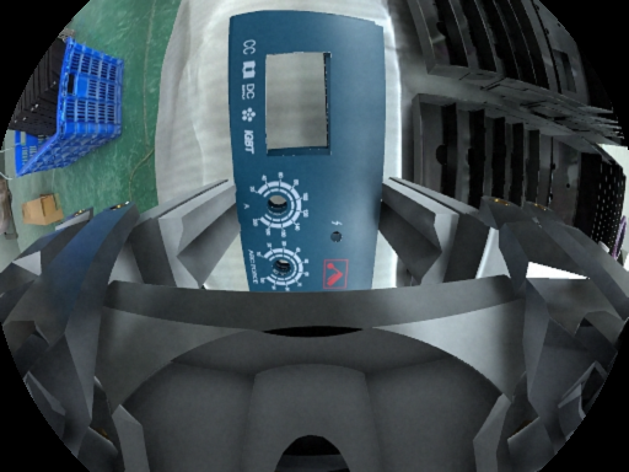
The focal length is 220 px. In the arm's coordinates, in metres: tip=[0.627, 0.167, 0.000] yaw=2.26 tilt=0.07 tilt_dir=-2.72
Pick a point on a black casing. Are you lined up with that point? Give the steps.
Black casing: pixel (434, 137)
Where the gripper would land: (307, 187)
Error right in the picture ≈ 0.085 m
Error up in the picture ≈ 0.039 m
Picture right, in the arm's axes = (cos(yaw), sin(yaw)) = (cos(2.26), sin(2.26)) = (-0.636, 0.772)
Picture up, in the arm's axes = (-sin(yaw), cos(yaw)) = (-0.772, -0.636)
Move = error right * picture right + error up * picture up = 0.085 * (-0.636, 0.772) + 0.039 * (-0.772, -0.636) = (-0.084, 0.041) m
New position = tip + move = (0.627, 0.167) + (-0.084, 0.041) = (0.543, 0.208) m
Distance to move = sqrt((-0.084)^2 + 0.041^2) = 0.093 m
Lined up (within 0.02 m)? 0.093 >= 0.02, so no
